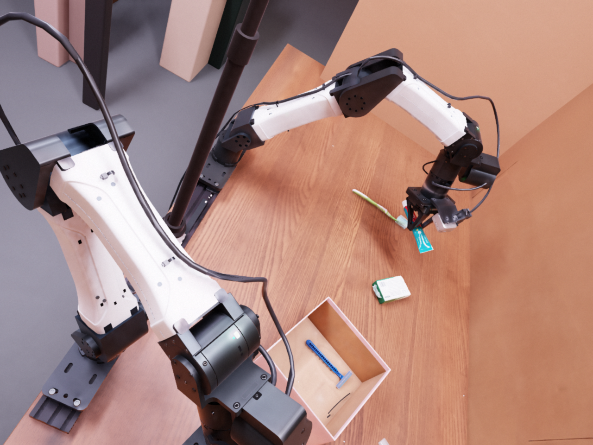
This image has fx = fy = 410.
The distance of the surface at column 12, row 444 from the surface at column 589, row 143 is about 1.341 metres.
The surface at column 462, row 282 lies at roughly 1.176 metres from the camera.
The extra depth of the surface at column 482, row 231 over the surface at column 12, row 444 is 0.666 metres.
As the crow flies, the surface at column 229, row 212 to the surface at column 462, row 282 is 0.688 metres.
